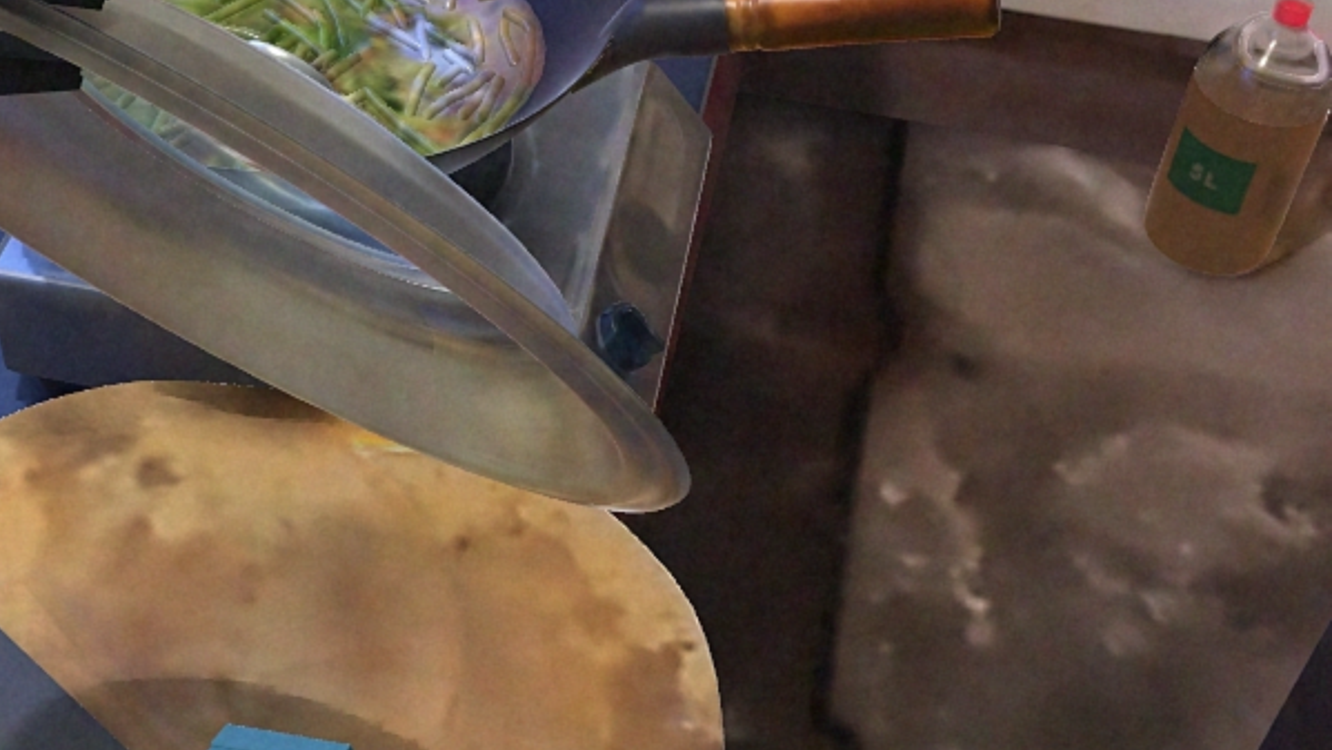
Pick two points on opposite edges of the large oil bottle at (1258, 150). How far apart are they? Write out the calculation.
True span ~ 15.6 cm
Edges: (1176, 118), (1304, 169)
Apparent span = sqrt((1304 - 1176)**2 + (169 - 118)**2) = 138 px
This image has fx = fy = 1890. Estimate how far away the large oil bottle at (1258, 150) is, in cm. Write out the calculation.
Distance from the camera = focal length * true span / apparent span = 1890 * 15.6 / 138 = 213.7 cm
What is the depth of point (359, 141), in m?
0.48
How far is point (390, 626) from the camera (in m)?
0.91
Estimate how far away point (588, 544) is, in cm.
95.2
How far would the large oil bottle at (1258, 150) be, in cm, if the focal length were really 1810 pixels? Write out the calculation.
Distance from the camera = focal length * true span / apparent span = 1810 * 15.6 / 138 = 204.6 cm
